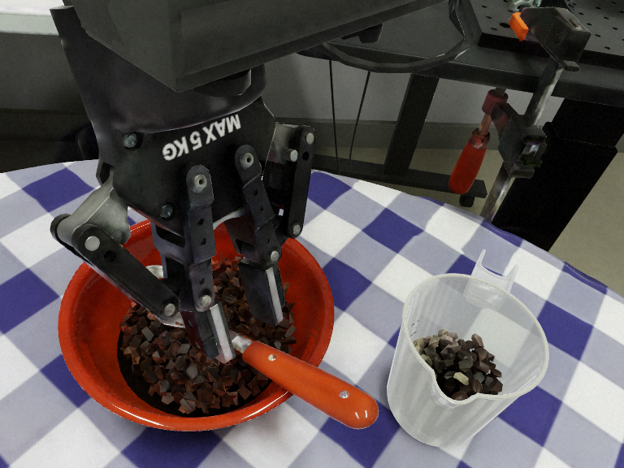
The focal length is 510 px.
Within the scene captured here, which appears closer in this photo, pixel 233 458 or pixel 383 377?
pixel 233 458

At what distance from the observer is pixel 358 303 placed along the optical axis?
40.0 centimetres

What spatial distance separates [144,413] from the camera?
0.259m

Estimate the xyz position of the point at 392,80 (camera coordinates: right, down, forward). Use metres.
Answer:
(0.268, -0.513, 1.701)

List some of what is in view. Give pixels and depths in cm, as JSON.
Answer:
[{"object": "clear measuring cup", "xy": [431, 425], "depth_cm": 30.1}, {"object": "red handled spoon", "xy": [296, 372], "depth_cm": 27.5}, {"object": "red bowl", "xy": [90, 364], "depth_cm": 29.1}]

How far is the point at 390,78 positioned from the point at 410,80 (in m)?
0.323

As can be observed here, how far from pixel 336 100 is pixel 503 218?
117.0cm

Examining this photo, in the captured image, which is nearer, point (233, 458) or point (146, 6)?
point (146, 6)

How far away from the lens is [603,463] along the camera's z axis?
1.094 feet

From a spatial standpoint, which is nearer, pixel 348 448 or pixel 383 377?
pixel 348 448

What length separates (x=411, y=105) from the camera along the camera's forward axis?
55.94 inches

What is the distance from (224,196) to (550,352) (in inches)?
11.67

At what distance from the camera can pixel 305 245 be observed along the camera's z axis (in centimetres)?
43.7

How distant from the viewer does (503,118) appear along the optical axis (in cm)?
46.2

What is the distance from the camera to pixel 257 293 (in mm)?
272

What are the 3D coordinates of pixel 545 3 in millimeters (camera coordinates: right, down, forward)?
(221, -218, 481)

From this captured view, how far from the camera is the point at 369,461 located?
31.4 cm

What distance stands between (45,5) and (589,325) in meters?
0.742
